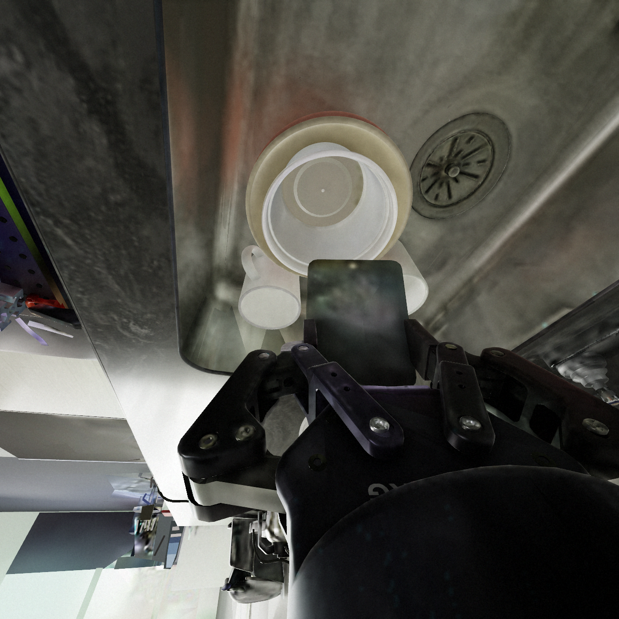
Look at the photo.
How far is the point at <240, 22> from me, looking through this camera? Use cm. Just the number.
20.1

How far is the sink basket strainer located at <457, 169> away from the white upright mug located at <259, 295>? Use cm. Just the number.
30.1

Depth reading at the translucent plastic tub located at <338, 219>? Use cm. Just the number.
29.9

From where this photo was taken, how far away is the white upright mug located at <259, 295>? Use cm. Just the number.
37.7

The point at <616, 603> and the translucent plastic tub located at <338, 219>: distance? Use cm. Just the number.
30.5

